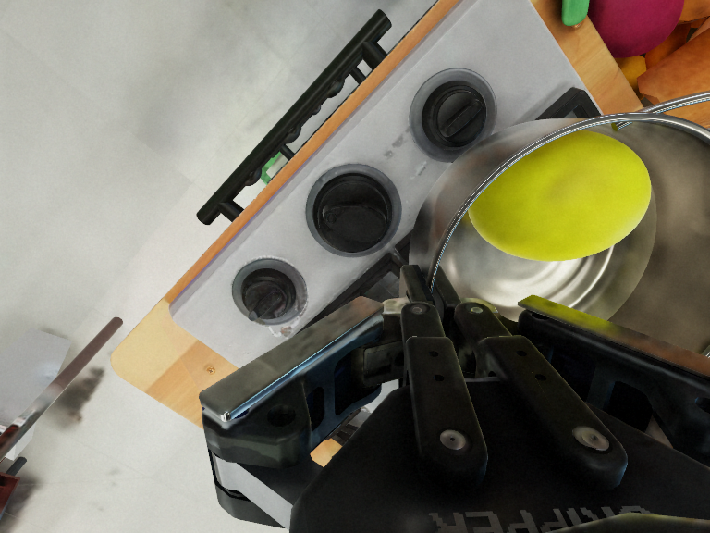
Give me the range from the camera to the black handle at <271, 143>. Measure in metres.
0.30
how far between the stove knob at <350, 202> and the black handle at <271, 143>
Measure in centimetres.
11
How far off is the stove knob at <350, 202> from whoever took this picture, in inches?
9
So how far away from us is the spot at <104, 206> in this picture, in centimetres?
83
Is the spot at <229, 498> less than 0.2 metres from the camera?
Yep.
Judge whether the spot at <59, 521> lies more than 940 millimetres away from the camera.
Yep.
